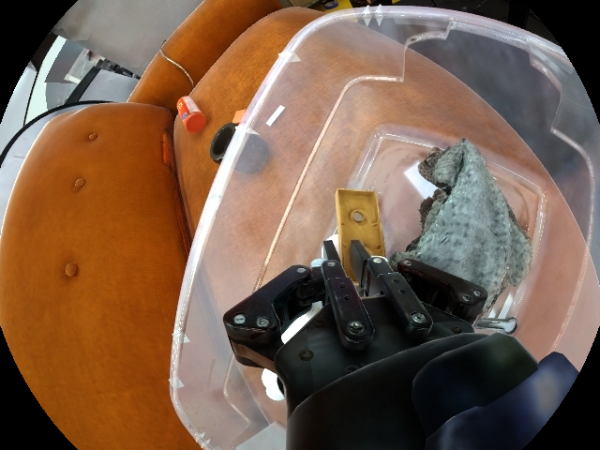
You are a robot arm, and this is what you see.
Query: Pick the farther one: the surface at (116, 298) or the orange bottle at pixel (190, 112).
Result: The orange bottle at pixel (190, 112)
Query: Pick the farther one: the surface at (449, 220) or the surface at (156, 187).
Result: The surface at (156, 187)
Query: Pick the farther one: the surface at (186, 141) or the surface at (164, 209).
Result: The surface at (186, 141)
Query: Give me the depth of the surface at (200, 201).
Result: 0.384 metres
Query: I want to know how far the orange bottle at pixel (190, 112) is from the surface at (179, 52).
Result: 0.304 metres
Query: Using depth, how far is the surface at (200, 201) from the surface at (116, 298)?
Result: 0.234 metres
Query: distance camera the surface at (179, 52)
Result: 0.435 metres
